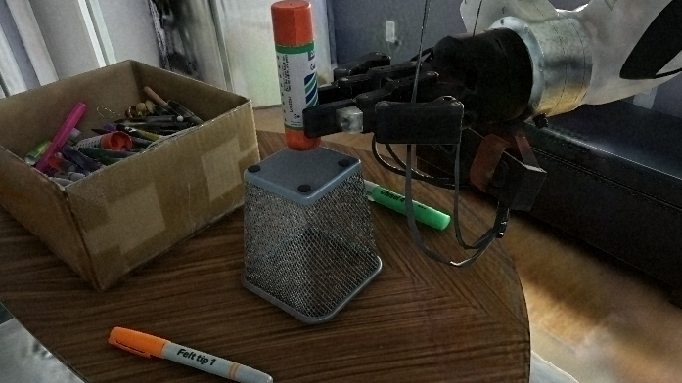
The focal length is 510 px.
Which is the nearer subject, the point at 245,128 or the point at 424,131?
the point at 424,131

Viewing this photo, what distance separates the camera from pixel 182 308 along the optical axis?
431mm

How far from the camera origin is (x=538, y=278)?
176.7 cm

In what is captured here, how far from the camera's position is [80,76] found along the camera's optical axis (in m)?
0.603

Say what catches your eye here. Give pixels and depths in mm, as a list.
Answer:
- green highlighter (420, 212): 506 mm
- glue stick (295, 93): 348 mm

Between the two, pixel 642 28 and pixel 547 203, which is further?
pixel 547 203

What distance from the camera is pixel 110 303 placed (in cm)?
43.9

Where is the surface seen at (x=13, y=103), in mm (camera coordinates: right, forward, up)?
(-351, 556, 95)

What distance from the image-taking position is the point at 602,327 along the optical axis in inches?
62.05

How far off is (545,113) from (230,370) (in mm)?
313

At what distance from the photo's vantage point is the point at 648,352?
4.895 ft

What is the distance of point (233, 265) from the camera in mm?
473

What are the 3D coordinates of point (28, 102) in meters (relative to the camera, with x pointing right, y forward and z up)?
(-0.341, 0.568, 0.098)

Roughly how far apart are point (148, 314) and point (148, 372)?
0.198 feet

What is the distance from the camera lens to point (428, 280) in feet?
1.464

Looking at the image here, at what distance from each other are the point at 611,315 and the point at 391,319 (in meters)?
1.479

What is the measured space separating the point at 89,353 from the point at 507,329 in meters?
0.321
